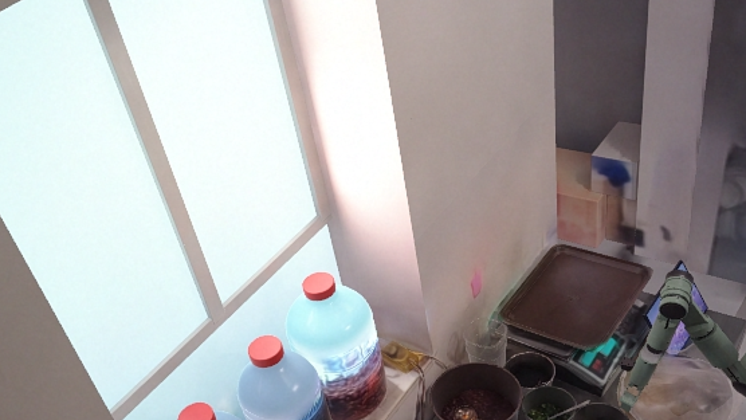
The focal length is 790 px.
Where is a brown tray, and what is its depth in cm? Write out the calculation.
Location: (570, 305)
Endpoints: (526, 277), (627, 312)
Span in the image = √((627 - 526)² + (312 - 277)²) = 107 px
Real span ≈ 30.3 cm
Distance = focal length · real span / span in the image = 790 · 30.3 / 107 = 223.7 cm
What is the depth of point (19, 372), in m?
1.111
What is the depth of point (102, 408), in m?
1.250
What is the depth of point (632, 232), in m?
3.606
